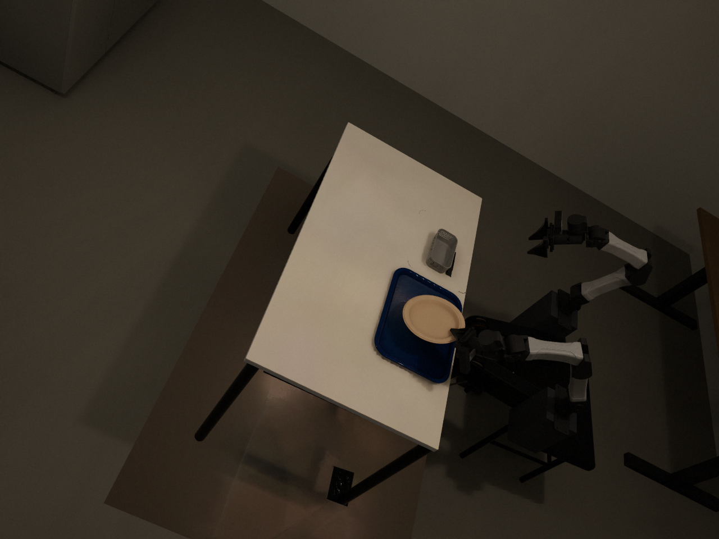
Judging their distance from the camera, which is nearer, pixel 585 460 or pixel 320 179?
pixel 585 460

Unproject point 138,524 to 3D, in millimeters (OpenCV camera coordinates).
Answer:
(-785, 907, 2300)

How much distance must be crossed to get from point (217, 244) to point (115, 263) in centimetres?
48.1

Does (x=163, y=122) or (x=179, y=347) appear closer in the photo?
(x=179, y=347)

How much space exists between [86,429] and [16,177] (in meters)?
1.18

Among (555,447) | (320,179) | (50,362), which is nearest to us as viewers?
(50,362)

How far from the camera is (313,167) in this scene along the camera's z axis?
3667 millimetres

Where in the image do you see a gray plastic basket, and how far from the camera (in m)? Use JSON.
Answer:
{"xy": [438, 256], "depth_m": 2.618}

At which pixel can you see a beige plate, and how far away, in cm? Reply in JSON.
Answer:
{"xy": [441, 318], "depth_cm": 230.9}

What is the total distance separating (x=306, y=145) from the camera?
3739 mm

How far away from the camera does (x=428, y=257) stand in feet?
8.39

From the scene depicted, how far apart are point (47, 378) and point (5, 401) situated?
0.16 metres

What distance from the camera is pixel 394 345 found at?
227.1 centimetres

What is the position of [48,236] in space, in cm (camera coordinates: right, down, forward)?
(-131.5, -13.9, 273.3)

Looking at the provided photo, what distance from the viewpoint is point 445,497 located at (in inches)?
114.46

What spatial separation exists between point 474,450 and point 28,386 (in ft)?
6.16

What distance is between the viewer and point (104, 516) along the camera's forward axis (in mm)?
2268

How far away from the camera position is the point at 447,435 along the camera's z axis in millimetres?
3093

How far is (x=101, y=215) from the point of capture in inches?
114.11
